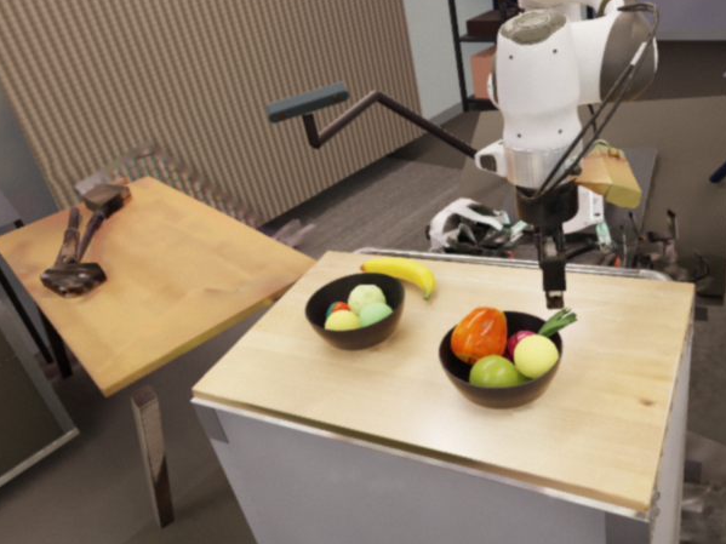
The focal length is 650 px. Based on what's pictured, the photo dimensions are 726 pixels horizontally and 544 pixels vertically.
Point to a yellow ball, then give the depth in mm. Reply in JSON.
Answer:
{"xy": [526, 359], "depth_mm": 865}

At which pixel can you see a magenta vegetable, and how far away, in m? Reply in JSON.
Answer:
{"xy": [550, 327], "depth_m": 0.894}

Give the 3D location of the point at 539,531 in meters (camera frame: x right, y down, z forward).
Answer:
(0.228, 0.334, 0.837)

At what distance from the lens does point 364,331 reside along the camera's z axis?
102.3cm

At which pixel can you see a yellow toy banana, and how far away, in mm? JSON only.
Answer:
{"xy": [426, 284], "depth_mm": 1166}

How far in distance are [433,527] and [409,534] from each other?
0.061 metres

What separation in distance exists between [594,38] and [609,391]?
1.502ft

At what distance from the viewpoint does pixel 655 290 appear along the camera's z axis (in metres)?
1.051

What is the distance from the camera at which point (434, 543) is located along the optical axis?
973 mm

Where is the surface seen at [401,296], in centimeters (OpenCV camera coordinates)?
(6.6, 4.1, 110.4)

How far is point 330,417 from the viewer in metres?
0.957

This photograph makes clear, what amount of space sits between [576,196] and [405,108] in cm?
99.9

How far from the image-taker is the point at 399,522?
0.989 meters

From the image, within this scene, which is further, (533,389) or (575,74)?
(533,389)

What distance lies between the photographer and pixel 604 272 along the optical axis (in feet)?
3.819

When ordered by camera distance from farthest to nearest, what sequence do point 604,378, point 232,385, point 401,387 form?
point 232,385 → point 401,387 → point 604,378

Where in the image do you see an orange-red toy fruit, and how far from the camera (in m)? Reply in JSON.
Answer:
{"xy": [475, 339], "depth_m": 0.910}

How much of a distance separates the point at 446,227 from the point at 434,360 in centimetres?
56.9

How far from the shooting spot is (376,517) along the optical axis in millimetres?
1013

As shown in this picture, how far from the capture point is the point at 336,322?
1.059 m

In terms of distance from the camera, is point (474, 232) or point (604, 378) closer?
point (604, 378)
